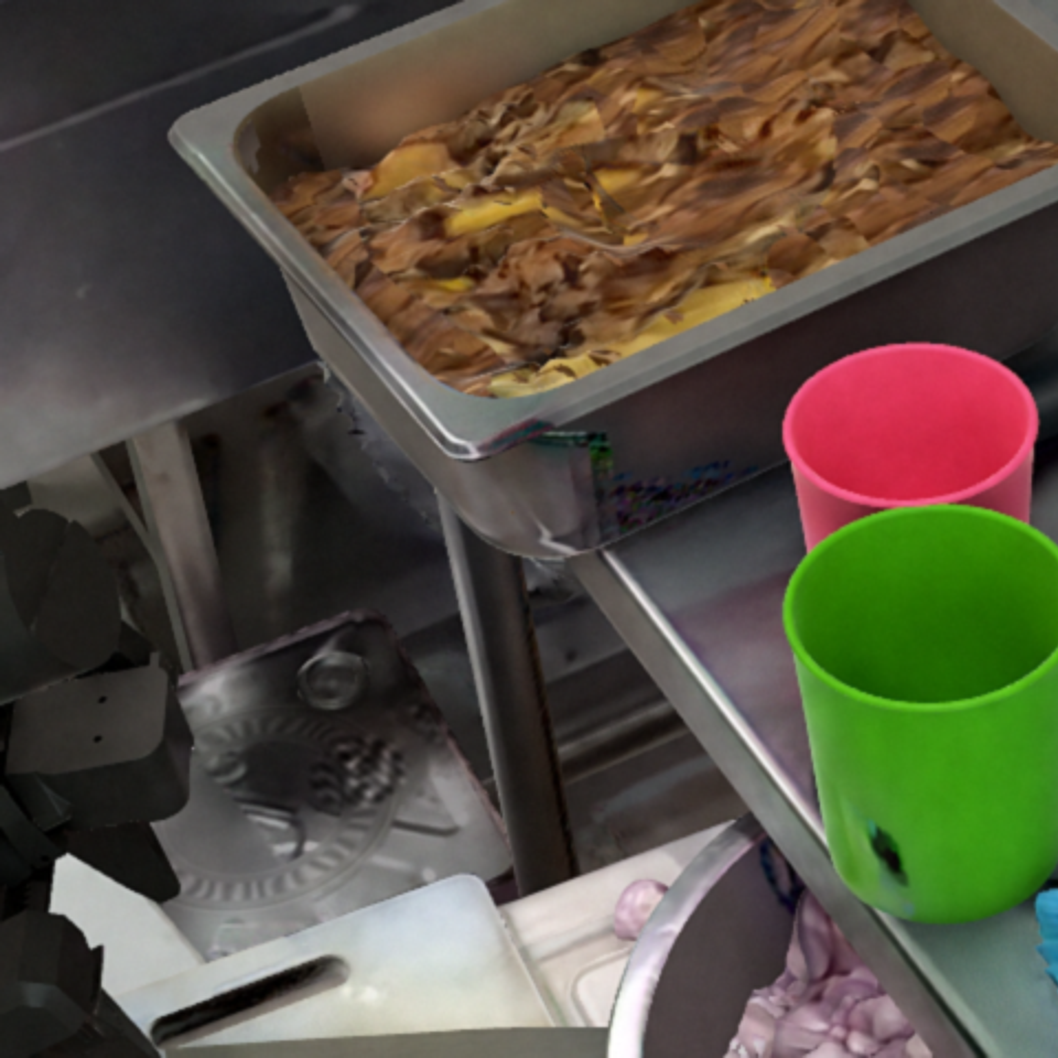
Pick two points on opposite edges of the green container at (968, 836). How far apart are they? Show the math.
Actual size ≈ 14.2 cm
Edge pixels: (933, 505), (933, 923)
Size in the image = 923 − 505 = 418 px
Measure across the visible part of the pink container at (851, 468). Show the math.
Actual size ≈ 8.7 cm
Edge pixels: (789, 456), (1037, 424)
Size in the image = √((1037 − 789)² + (456 − 424)²) = 250 px
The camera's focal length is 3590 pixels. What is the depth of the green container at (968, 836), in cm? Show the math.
Distance from the camera = focal length × actual size ÷ size in the image = 3590 × 14.2 ÷ 418 = 122.0 cm
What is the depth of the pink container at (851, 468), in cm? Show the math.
Distance from the camera = focal length × actual size ÷ size in the image = 3590 × 8.7 ÷ 250 = 124.9 cm
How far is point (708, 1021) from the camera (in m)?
1.333
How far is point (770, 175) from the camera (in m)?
1.450
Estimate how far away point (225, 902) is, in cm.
192.5
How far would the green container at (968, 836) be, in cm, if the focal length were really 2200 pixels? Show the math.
Distance from the camera = focal length × actual size ÷ size in the image = 2200 × 14.2 ÷ 418 = 74.7 cm
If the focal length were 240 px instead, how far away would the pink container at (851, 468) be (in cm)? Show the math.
Distance from the camera = focal length × actual size ÷ size in the image = 240 × 8.7 ÷ 250 = 8.4 cm
